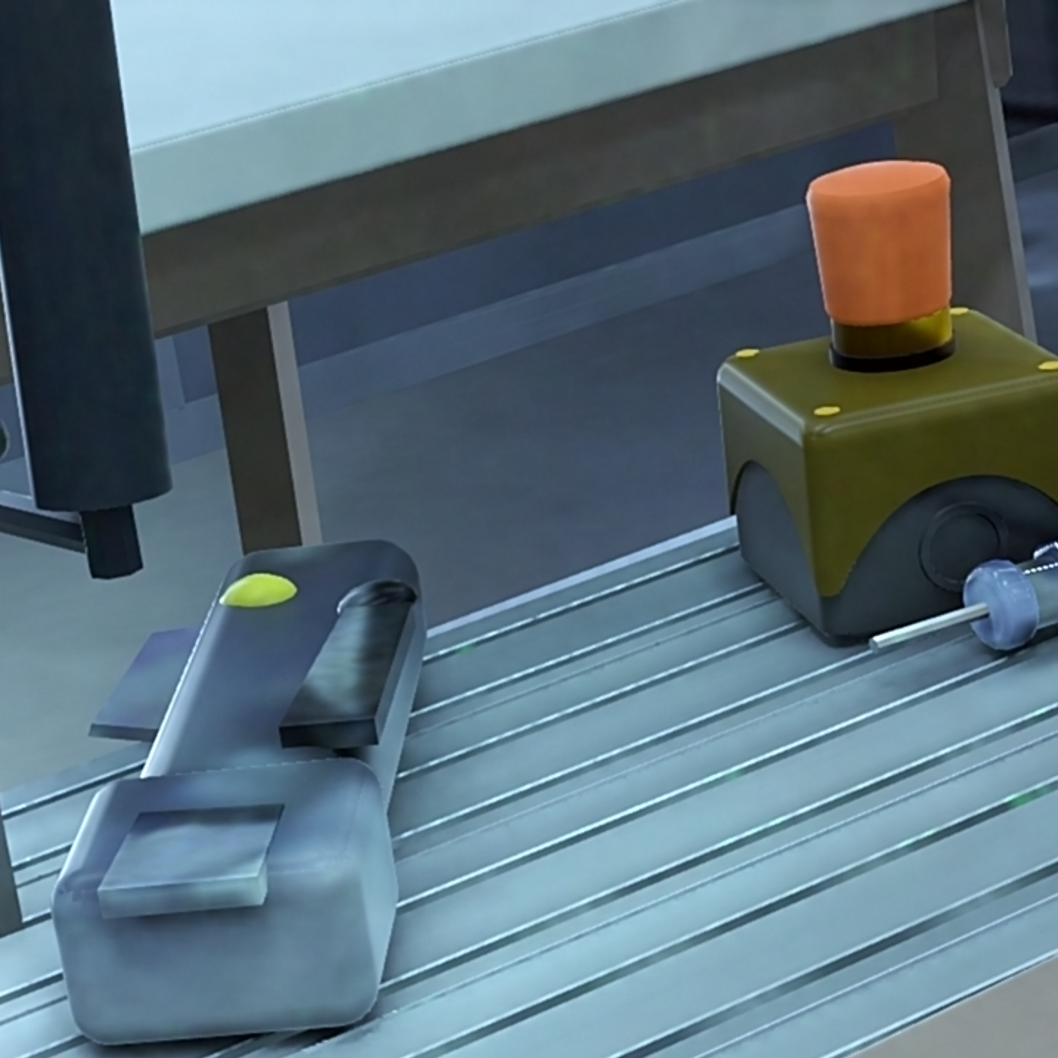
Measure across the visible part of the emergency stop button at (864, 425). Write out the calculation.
Physical size ≈ 8.2 cm
Edge pixels: (736, 521), (1000, 324)
Size in pixels = √((1000 - 736)² + (521 - 324)²) = 329 px
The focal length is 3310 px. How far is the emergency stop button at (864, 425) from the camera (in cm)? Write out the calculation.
Depth = focal length · physical size / size in pixels = 3310 · 8.2 / 329 = 82.5 cm
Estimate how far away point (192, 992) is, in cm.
64.6
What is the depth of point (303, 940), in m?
0.64
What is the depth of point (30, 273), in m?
0.56
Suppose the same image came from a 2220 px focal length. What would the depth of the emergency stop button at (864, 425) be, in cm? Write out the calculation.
Depth = focal length · physical size / size in pixels = 2220 · 8.2 / 329 = 55.3 cm
